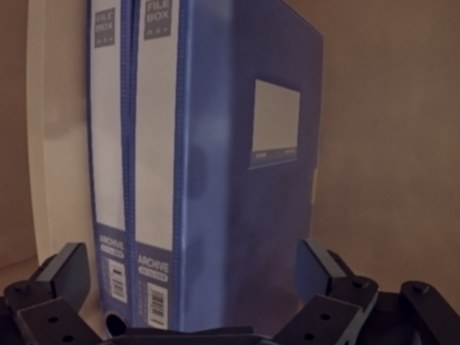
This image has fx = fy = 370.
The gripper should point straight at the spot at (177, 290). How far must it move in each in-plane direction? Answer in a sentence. Adjust 8 mm left and 33 mm down.
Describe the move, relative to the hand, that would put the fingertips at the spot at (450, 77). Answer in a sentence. Shift 301 mm right, 114 mm up and 235 mm forward.
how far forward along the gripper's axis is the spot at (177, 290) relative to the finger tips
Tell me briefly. 31 mm from the fingertips.
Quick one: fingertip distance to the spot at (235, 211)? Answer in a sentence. The fingertips are 82 mm from the spot at (235, 211).
